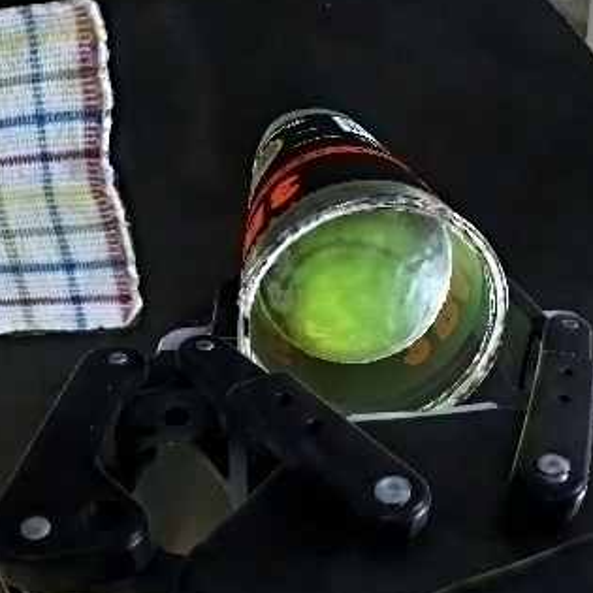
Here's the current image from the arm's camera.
Q1. Quick sanity check: point (268, 95) more than 76cm out from the camera? Answer yes or no.
A1. no

Q2. need distance point (563, 460) to point (187, 51)
Measure in cm.
A2. 33.6cm

Q3. depth of point (300, 375)
Measure in cm.
A3. 18.4cm

